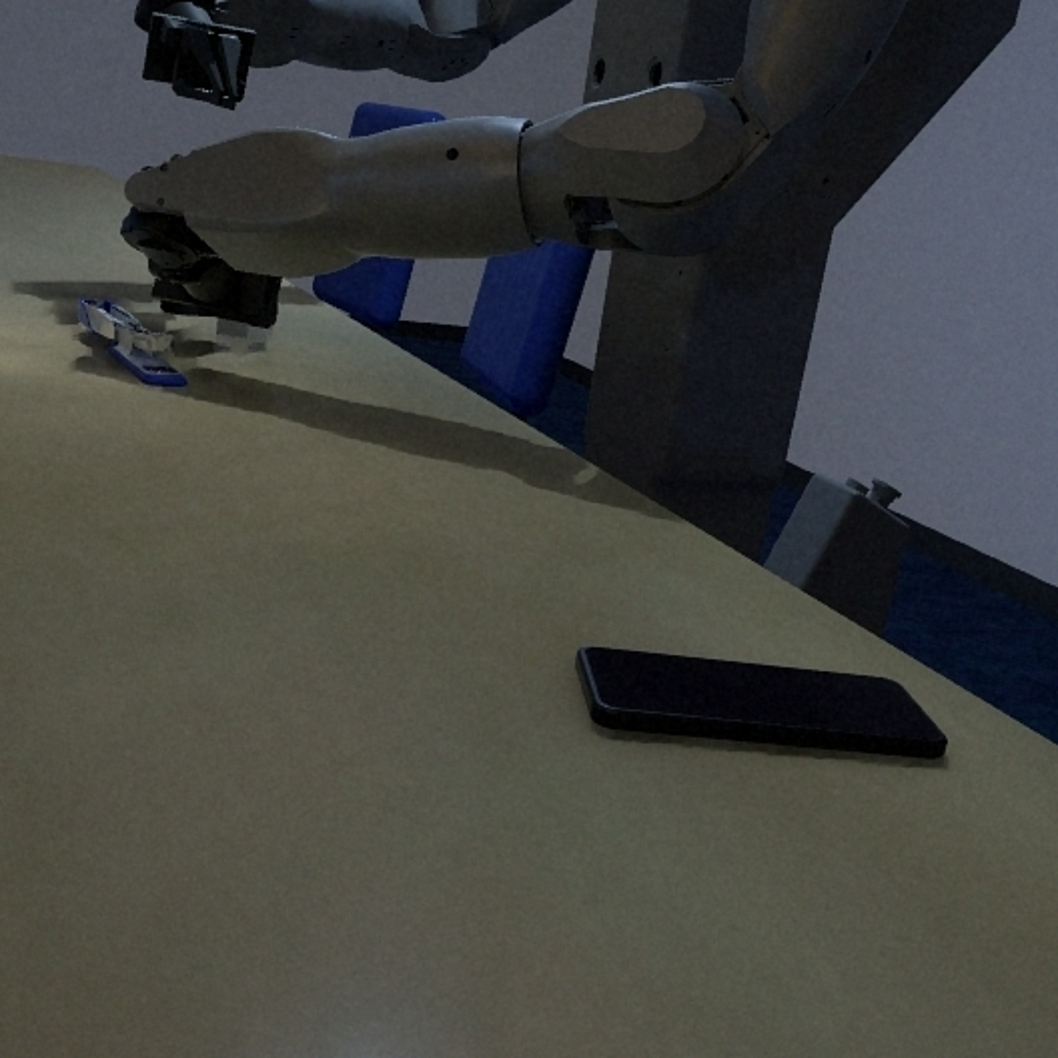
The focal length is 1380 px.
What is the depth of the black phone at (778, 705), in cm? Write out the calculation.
Actual span: about 15.6 cm
Endpoints: (579, 685), (933, 722)
Span in the image = sqrt((933 - 579)^2 + (722 - 685)^2) = 356 px
Distance from the camera = focal length * actual span / span in the image = 1380 * 15.6 / 356 = 60.5 cm
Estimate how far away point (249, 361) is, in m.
1.23
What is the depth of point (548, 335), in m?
2.32
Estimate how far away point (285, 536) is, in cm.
74.9
